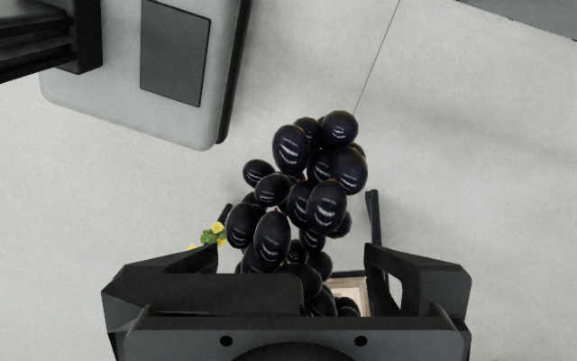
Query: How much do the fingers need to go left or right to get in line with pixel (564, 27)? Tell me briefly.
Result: Approximately 30.5cm to the right.
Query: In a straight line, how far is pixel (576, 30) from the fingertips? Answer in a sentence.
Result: Pixel (576, 30) is 41.6cm away.
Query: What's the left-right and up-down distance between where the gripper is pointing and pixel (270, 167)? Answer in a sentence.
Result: Go 1.2cm to the left and 4.9cm up.
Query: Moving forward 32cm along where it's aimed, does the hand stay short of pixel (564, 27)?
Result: No
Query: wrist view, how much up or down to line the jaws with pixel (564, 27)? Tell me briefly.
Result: Around 15.2cm up, I think.
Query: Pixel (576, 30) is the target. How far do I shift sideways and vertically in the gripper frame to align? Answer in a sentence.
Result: It's 31.7cm to the right and 14.9cm up in the gripper's frame.
